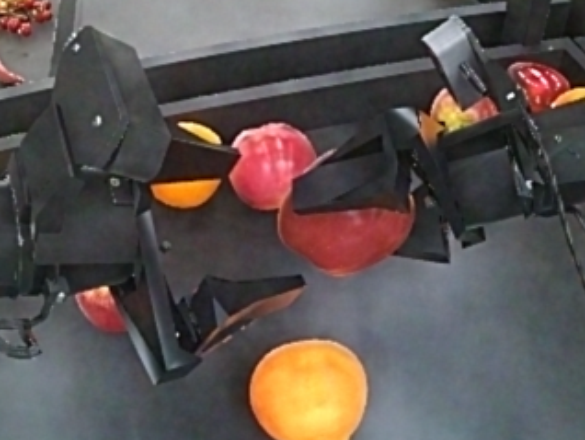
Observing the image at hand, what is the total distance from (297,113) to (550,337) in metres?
0.406

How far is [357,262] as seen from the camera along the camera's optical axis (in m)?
0.350

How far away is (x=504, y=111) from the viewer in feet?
1.043

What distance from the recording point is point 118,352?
0.563 metres

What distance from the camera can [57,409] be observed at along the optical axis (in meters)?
0.521

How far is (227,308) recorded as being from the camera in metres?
0.257

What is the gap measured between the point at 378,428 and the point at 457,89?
0.308 metres

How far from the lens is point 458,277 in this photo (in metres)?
0.613

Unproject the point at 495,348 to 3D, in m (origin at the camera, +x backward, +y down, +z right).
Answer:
(-0.556, 0.129, 0.202)

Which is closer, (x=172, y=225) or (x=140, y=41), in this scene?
(x=172, y=225)

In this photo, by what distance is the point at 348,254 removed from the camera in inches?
13.51

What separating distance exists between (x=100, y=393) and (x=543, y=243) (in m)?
0.498

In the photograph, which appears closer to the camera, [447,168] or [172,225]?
[447,168]

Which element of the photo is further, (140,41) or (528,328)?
(140,41)

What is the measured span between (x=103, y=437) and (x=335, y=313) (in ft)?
0.836

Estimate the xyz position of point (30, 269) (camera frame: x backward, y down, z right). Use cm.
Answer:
(-23.5, 2.3, -11.1)

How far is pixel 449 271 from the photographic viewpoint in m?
0.618
